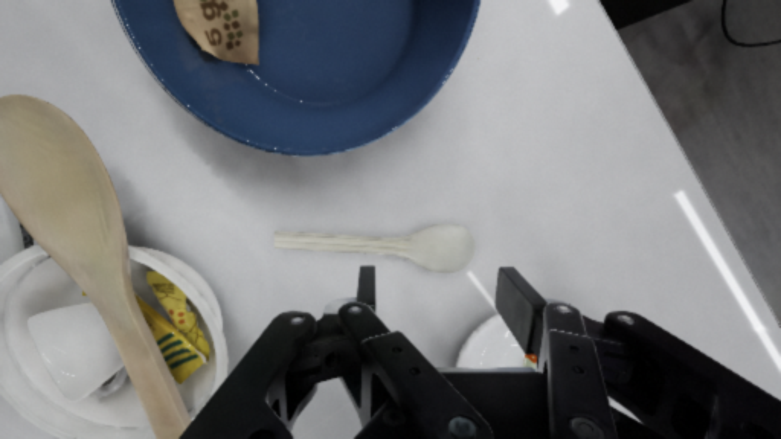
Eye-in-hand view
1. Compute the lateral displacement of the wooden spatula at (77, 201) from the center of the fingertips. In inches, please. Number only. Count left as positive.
7.5
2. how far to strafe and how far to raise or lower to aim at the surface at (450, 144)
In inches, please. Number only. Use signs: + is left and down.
-1.1, -2.3
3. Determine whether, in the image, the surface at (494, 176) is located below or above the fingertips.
above
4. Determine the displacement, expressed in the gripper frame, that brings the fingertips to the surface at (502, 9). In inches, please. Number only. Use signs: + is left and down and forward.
-2.3, -5.7, 4.0
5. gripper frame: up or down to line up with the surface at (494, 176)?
up
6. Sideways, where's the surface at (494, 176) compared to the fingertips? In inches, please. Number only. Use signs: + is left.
-2.4
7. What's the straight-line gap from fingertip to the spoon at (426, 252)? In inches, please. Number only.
3.6
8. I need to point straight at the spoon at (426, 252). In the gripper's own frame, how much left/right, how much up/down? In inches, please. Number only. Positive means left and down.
-0.4, 0.8
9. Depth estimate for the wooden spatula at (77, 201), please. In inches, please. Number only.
7.7
